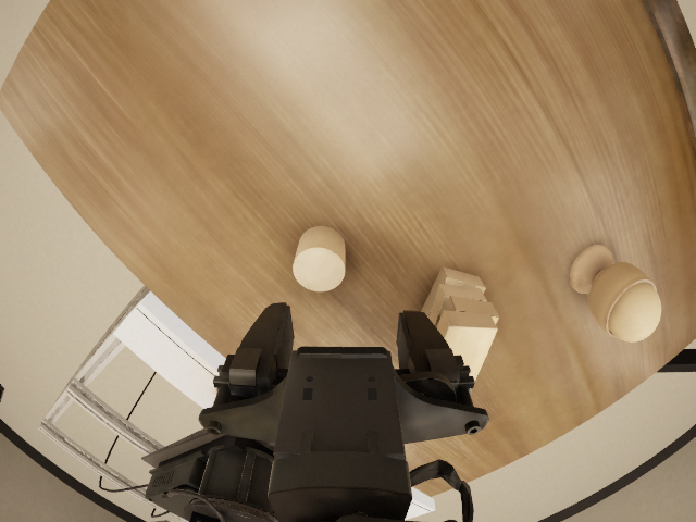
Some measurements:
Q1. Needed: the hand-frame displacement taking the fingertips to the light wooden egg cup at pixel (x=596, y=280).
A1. It needs 167 millimeters to the right, 3 millimeters up and 31 millimeters forward.

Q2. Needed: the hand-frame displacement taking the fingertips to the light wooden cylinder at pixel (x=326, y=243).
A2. It needs 10 millimeters to the left, 23 millimeters up and 40 millimeters forward.

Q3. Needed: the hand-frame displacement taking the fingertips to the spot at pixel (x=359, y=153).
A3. It needs 8 millimeters to the right, 69 millimeters up and 63 millimeters forward.

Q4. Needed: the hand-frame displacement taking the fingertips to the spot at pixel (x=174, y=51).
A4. It needs 99 millimeters to the left, 137 millimeters up and 62 millimeters forward.

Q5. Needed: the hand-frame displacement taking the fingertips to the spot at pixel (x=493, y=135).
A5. It needs 87 millimeters to the right, 83 millimeters up and 63 millimeters forward.

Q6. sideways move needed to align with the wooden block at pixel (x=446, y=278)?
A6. From here, 63 millimeters to the right.

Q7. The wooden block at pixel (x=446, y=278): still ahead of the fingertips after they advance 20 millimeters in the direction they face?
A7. Yes

